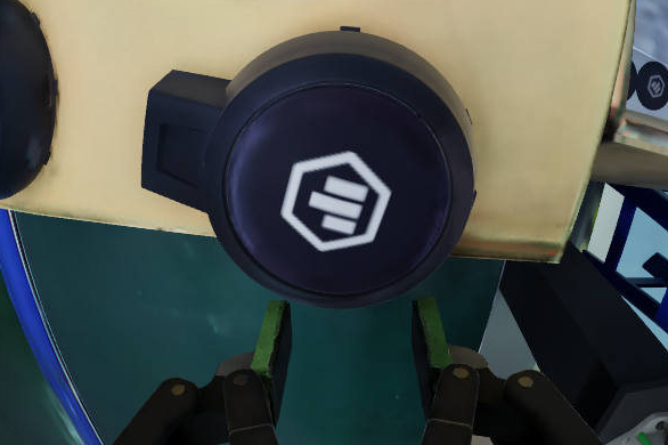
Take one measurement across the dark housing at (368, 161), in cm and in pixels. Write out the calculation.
True size ≈ 8.8 cm
Opposite edges: (193, 208), (474, 133)
Size in pixels = √((474 - 193)² + (208 - 133)²) = 291 px
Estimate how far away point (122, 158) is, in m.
0.14
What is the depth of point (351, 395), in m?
0.33
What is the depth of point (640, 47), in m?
0.34
